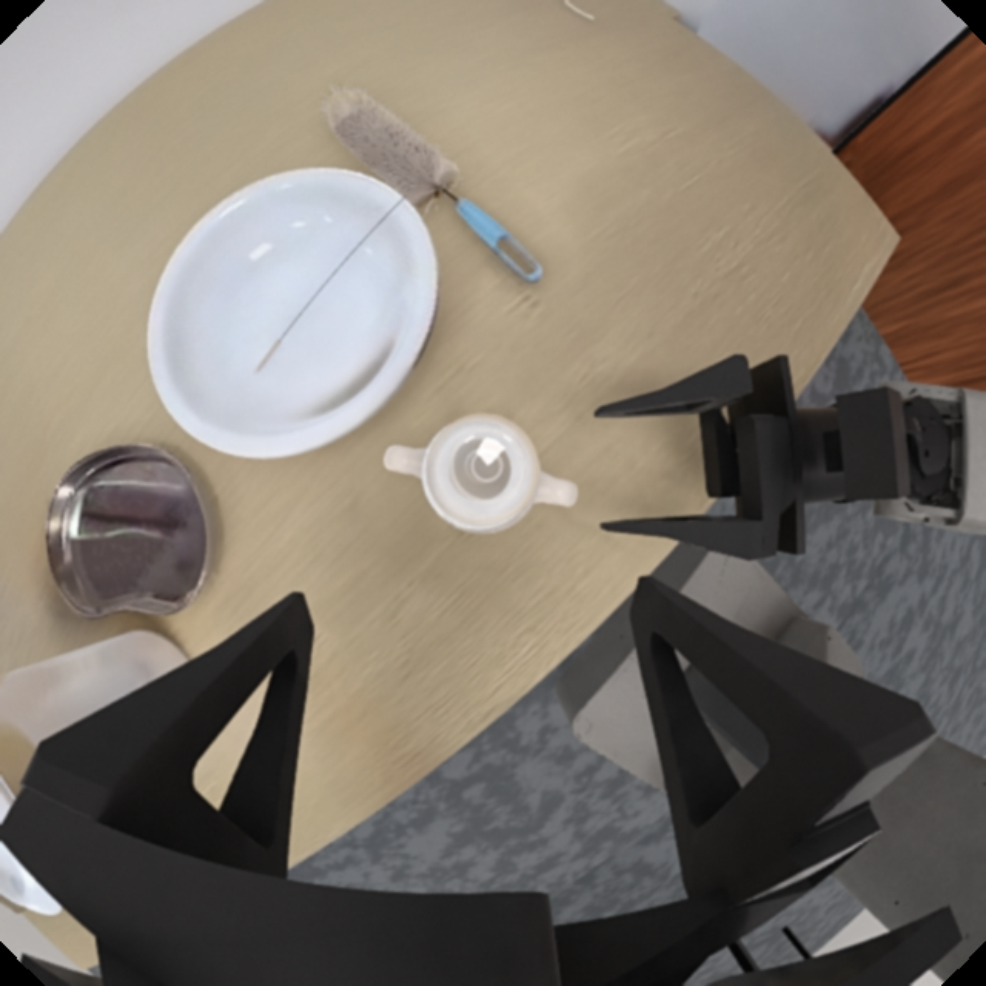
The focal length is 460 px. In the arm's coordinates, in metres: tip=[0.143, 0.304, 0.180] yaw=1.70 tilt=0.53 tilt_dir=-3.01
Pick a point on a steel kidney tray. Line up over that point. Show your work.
Steel kidney tray: pixel (139, 555)
Spot straight below the gripper: (467, 538)
Gap right in the image ≈ -0.262 m
Gap up in the image ≈ -0.014 m
Image right, in the arm's axes = (cos(yaw), sin(yaw)) = (cos(1.70), sin(1.70)) = (-0.129, 0.992)
Image up, in the arm's axes = (-sin(yaw), cos(yaw)) = (-0.992, -0.129)
Move = gap right × image right + gap up × image up = -0.262 × (-0.129, 0.992) + (-0.014) × (-0.992, -0.129) = (0.048, -0.258) m
New position = tip + move = (0.143, 0.304) + (0.048, -0.258) = (0.191, 0.046) m
Length of the move = √(0.048² + (-0.258)²) = 0.262 m
Lined up already (within 0.02 m)? 0.262 ≥ 0.02, so no
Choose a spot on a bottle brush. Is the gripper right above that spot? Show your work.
Bottle brush: pixel (370, 137)
Spot straight below the gripper: (467, 538)
Gap right in the image ≈ -0.074 m
Gap up in the image ≈ 0.302 m
Image right, in the arm's axes = (cos(yaw), sin(yaw)) = (cos(1.70), sin(1.70)) = (-0.129, 0.992)
Image up, in the arm's axes = (-sin(yaw), cos(yaw)) = (-0.992, -0.129)
Move = gap right × image right + gap up × image up = -0.074 × (-0.129, 0.992) + 0.302 × (-0.992, -0.129) = (-0.290, -0.112) m
New position = tip + move = (0.143, 0.304) + (-0.290, -0.112) = (-0.147, 0.192) m
Length of the move = √((-0.290)² + (-0.112)²) = 0.311 m
Lined up (within 0.02 m)? 0.311 ≥ 0.02, so no
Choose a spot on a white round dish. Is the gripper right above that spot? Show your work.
White round dish: pixel (282, 239)
Spot straight below the gripper: (467, 538)
Gap right in the image ≈ -0.136 m
Gap up in the image ≈ 0.219 m
Image right, in the arm's axes = (cos(yaw), sin(yaw)) = (cos(1.70), sin(1.70)) = (-0.129, 0.992)
Image up, in the arm's axes = (-sin(yaw), cos(yaw)) = (-0.992, -0.129)
Move = gap right × image right + gap up × image up = -0.136 × (-0.129, 0.992) + 0.219 × (-0.992, -0.129) = (-0.200, -0.163) m
New position = tip + move = (0.143, 0.304) + (-0.200, -0.163) = (-0.057, 0.141) m
Length of the move = √((-0.200)² + (-0.163)²) = 0.258 m
Lined up (within 0.02 m)? 0.258 ≥ 0.02, so no
